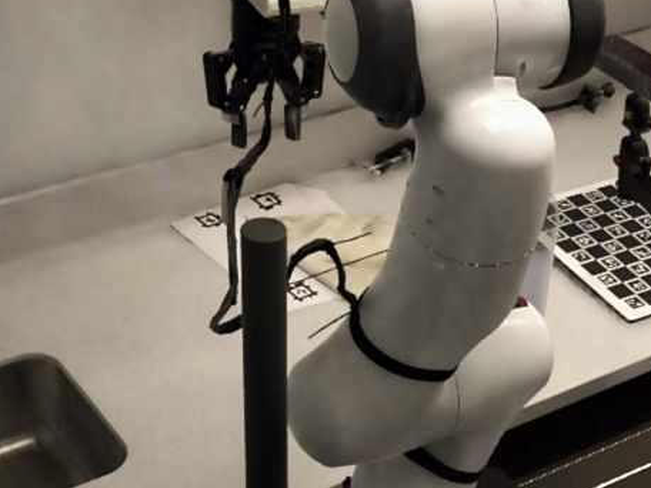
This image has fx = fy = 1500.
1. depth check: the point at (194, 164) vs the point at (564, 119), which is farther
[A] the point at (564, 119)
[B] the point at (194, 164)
A
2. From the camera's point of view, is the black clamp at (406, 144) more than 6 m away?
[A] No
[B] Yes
A
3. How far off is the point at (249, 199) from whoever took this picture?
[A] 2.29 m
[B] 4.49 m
A
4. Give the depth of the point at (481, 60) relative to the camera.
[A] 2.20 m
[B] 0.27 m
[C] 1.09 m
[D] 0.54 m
C
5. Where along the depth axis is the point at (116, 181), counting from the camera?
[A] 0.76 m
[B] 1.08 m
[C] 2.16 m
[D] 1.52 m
C
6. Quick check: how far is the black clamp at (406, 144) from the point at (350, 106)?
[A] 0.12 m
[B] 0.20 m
A
